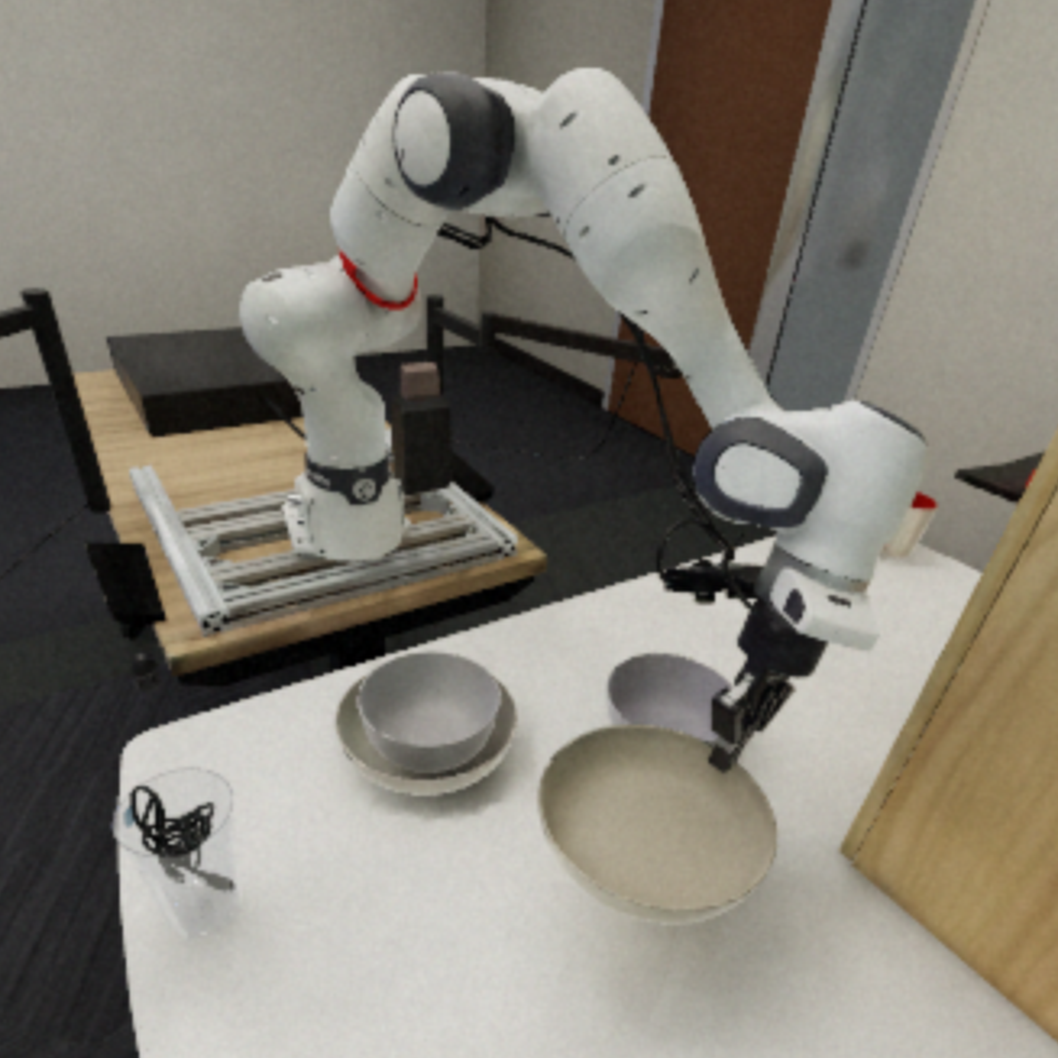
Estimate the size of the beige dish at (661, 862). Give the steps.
Physical size ≈ 21.5 cm
Opposite edges: (541, 825), (775, 825)
Size in the image = 775 - 541 = 234 px
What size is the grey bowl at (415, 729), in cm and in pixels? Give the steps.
Physical size ≈ 16.7 cm
Opposite edges: (359, 711), (497, 711)
Size in the image = 497 - 359 = 138 px
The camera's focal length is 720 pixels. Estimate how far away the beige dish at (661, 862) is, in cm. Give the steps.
Distance = focal length × physical size / size in the image = 720 × 21.5 / 234 = 66.2 cm
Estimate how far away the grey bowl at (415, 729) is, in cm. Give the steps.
Distance = focal length × physical size / size in the image = 720 × 16.7 / 138 = 87.1 cm
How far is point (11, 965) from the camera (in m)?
1.347
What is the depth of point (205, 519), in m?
1.174
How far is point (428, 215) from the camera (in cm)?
77.1
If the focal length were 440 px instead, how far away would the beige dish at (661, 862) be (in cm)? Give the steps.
Distance = focal length × physical size / size in the image = 440 × 21.5 / 234 = 40.4 cm
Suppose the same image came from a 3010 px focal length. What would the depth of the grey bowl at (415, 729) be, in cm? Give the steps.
Distance = focal length × physical size / size in the image = 3010 × 16.7 / 138 = 364.3 cm
